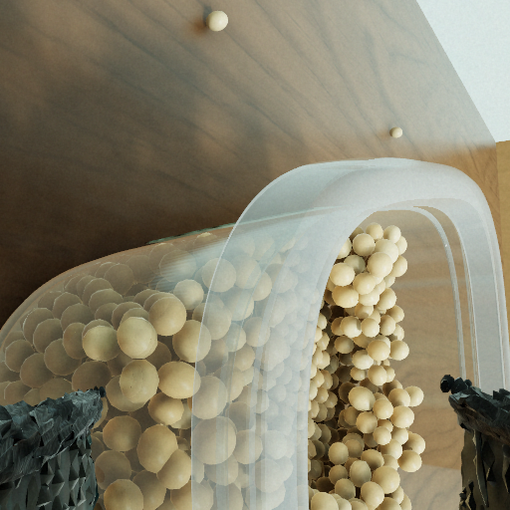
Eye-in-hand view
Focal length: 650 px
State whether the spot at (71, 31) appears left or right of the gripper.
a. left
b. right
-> a.
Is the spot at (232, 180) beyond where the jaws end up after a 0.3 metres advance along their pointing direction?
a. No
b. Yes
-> a.
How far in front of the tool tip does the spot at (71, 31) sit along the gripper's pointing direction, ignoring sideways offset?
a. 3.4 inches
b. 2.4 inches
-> a.
